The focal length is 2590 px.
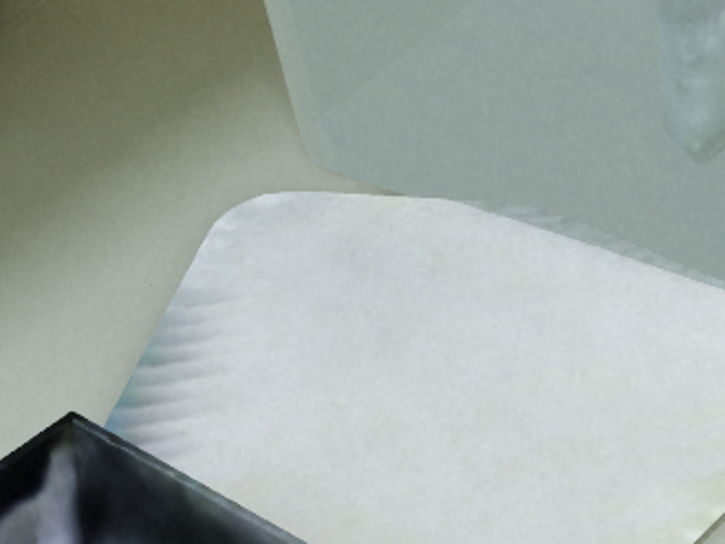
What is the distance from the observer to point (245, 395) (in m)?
0.832

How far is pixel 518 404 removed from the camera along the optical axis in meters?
0.818

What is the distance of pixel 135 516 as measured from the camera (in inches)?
29.46

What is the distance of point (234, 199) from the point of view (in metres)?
0.942

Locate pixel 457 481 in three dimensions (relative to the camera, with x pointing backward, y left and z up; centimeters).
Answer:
(-78.9, -2.9, -6.4)

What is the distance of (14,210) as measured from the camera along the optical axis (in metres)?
0.946

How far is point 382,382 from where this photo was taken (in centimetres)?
83.3

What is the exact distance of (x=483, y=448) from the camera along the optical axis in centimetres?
80.1

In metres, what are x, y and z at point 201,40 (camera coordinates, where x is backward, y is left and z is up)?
(-1.040, 0.064, 0.093)

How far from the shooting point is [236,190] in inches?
37.27

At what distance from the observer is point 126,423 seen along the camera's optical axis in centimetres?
82.6

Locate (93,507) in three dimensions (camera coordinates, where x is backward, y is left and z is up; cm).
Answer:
(-76.1, 7.9, -6.9)

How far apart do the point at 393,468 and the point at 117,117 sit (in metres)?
0.253
